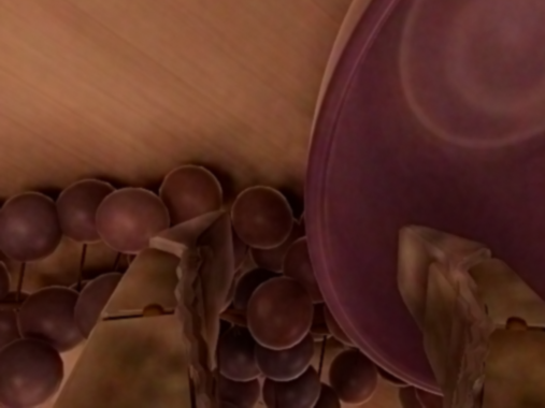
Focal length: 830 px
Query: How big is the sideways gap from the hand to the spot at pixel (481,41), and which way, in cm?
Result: That's 4.2 centimeters right.
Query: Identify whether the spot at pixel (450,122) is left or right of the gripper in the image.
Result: That's right.
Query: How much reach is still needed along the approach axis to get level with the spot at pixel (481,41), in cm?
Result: About 8.5 centimeters, forward only.
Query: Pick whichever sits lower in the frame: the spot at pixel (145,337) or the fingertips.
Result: The spot at pixel (145,337) is lower in the frame.
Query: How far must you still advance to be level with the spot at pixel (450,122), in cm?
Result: The spot at pixel (450,122) is 8.2 centimeters ahead.
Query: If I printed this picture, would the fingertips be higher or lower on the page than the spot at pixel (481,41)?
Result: In the picture, the fingertips appear lower than the spot at pixel (481,41).
